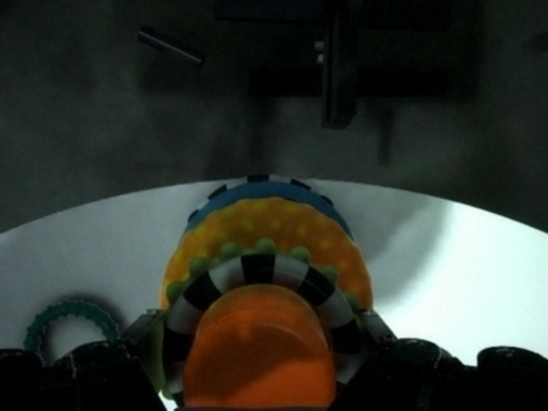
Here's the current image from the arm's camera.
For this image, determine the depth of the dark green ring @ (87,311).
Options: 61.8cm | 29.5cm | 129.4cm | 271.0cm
29.5cm
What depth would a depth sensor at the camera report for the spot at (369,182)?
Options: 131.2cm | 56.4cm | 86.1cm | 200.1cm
131.2cm
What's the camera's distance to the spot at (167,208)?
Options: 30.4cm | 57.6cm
30.4cm
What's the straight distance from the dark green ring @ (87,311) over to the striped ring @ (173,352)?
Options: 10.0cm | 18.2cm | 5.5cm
18.2cm
